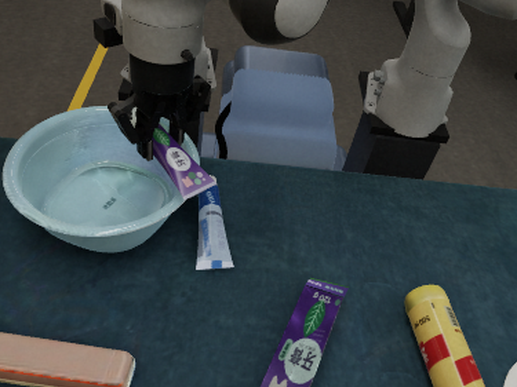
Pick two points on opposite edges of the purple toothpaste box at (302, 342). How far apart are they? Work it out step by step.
Actual size ~ 5.5 cm
Edge pixels: (282, 334), (323, 350)
Apparent size = sqrt((323 - 282)**2 + (350 - 334)**2) = 44 px
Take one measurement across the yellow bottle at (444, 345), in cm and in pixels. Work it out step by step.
Actual size ~ 6.0 cm
Edge pixels: (421, 355), (464, 337)
Apparent size = sqrt((464 - 421)**2 + (355 - 337)**2) = 47 px
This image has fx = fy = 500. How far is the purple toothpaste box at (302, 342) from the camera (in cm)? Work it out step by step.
Depth = focal length * actual size / apparent size = 500 * 5.5 / 44 = 62.5 cm
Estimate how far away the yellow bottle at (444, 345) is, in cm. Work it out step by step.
Depth = focal length * actual size / apparent size = 500 * 6.0 / 47 = 63.8 cm
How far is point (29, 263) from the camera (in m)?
0.670
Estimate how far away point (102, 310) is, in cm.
64.3
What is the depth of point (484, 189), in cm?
96.8
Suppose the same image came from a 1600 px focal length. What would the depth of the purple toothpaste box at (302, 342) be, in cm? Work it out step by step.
Depth = focal length * actual size / apparent size = 1600 * 5.5 / 44 = 200.0 cm
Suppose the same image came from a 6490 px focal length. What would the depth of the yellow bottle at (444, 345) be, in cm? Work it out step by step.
Depth = focal length * actual size / apparent size = 6490 * 6.0 / 47 = 828.5 cm
